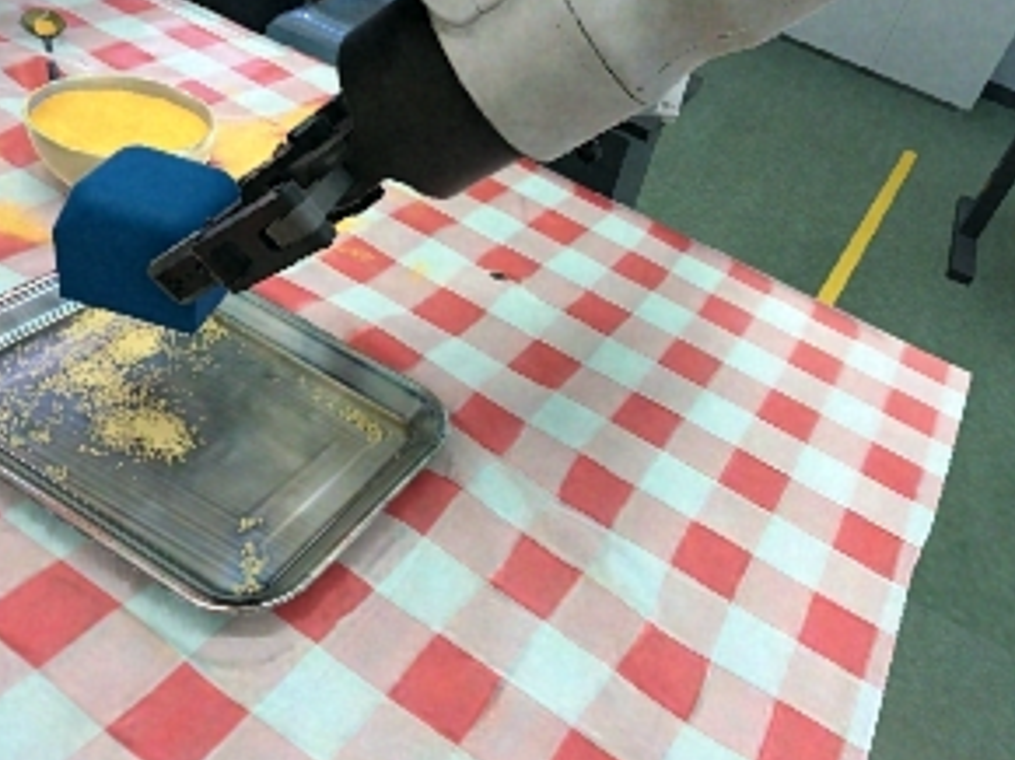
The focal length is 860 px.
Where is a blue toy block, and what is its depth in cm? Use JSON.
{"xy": [96, 243], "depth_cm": 36.6}
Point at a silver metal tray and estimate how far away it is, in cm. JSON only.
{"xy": [281, 429], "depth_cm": 47.5}
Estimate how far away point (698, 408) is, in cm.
58.7
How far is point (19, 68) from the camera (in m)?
0.673
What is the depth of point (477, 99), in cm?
29.6
